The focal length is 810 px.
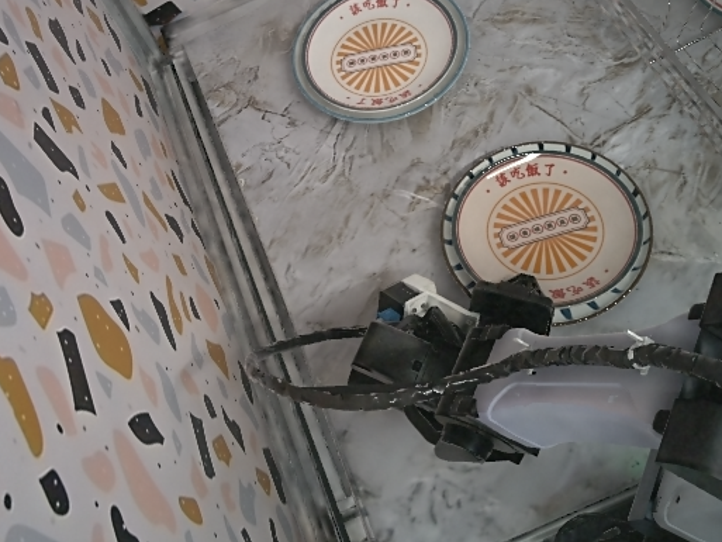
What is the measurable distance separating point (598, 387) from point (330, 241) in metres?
0.489

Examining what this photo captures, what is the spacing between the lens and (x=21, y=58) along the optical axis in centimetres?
59.6

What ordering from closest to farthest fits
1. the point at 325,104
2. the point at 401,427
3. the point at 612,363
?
the point at 612,363
the point at 401,427
the point at 325,104

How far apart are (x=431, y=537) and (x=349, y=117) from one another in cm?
44.4

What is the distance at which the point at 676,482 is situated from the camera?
1.755ft

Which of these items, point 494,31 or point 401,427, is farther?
point 494,31

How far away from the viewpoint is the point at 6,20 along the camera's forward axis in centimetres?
59.7

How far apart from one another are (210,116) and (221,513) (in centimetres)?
53.5

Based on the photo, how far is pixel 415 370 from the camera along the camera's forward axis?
59.7cm

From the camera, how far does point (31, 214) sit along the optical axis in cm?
49.3

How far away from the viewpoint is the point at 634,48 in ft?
2.932

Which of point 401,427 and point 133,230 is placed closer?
point 133,230

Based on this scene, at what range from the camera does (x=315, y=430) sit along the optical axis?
80.0 centimetres

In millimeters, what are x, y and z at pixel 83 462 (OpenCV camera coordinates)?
(-144, 99, 421)

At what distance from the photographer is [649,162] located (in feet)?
2.745

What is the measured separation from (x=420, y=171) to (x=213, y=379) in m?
0.321

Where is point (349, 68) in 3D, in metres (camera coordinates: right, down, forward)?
(-0.013, -0.236, 0.934)
